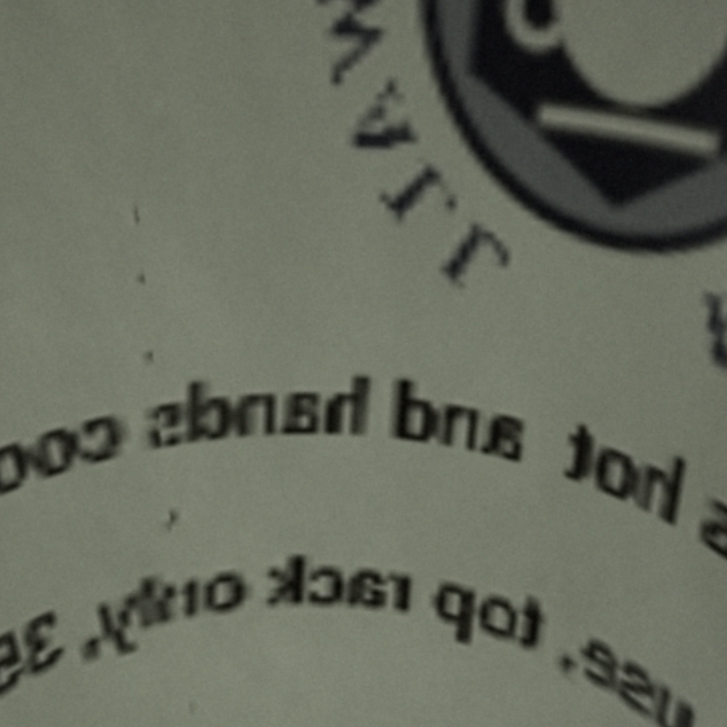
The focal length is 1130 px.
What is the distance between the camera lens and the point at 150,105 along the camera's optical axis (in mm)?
74

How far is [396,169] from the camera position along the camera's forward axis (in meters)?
0.08

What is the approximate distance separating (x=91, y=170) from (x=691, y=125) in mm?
38

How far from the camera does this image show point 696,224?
68mm

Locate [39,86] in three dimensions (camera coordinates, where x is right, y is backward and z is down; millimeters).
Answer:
(-20, -70, -17)

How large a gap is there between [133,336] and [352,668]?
3.3cm

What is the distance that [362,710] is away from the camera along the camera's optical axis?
3.62 inches

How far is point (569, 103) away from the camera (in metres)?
0.07

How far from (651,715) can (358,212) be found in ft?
0.13

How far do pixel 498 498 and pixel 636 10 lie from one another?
3.5 cm

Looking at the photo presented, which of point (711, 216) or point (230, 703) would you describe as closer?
point (711, 216)

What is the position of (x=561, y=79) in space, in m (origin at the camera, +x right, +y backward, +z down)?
(0.012, -0.071, -0.018)

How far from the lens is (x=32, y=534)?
7.9cm

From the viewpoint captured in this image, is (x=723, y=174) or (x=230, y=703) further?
(x=230, y=703)

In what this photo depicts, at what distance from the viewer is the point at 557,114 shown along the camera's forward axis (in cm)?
7.2

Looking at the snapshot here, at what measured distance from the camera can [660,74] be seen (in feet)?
0.22

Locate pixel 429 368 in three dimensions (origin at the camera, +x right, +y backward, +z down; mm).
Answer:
(5, -81, 0)

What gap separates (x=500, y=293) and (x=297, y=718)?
0.04m

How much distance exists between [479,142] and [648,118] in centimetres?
1.1

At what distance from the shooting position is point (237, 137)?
2.98 inches
